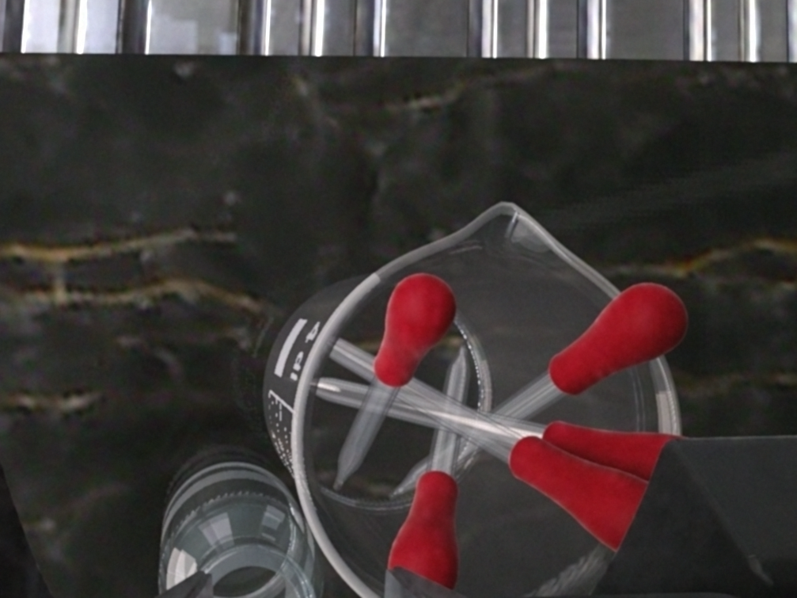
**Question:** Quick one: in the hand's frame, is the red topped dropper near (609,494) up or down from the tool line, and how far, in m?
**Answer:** up by 0.004 meters

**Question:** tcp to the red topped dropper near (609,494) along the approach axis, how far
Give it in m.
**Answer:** roughly 0.017 meters

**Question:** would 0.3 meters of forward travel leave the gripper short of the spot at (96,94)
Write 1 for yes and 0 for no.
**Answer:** 0

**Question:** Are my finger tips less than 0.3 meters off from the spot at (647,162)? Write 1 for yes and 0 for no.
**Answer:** 1

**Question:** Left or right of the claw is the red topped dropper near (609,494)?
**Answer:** right

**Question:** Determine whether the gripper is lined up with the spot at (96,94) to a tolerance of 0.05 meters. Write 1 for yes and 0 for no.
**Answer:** 0

